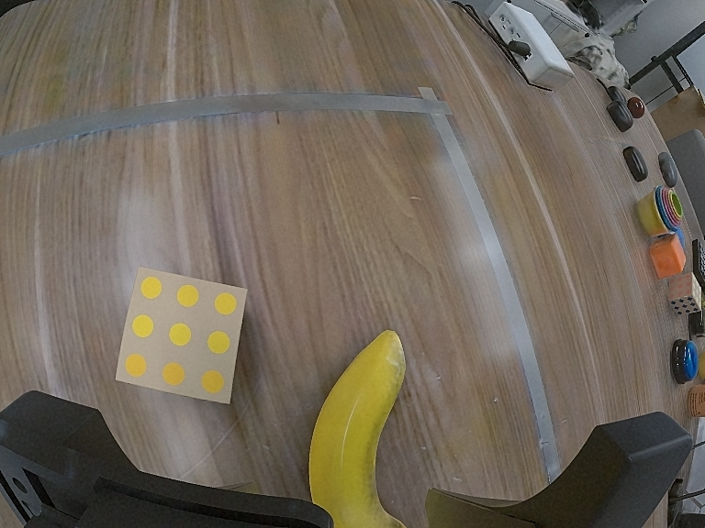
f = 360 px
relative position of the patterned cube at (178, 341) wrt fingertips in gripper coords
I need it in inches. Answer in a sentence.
Go 3.0 in left, 2.3 in up and 1.2 in forward.
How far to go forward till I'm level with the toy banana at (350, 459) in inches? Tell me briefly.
The toy banana: 1.7 in.
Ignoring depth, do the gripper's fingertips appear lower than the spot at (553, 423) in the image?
Yes.
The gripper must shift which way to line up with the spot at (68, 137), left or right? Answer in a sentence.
That's left.
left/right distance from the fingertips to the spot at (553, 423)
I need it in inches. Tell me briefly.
Just about 7.5 in right.
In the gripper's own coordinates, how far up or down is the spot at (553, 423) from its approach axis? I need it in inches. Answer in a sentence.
The gripper's vertical error to the spot at (553, 423), expressed in its own frame, is 3.1 in down.
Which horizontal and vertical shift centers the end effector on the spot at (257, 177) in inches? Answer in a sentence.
Slide 2.5 in left and 5.2 in up.
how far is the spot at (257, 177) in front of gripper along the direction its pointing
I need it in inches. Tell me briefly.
Around 5.8 in to go.
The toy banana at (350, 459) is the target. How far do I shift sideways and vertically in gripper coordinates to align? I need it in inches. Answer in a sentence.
To center the toy banana at (350, 459) on the tool axis, the gripper moves 0.1 in right and 0.7 in down.
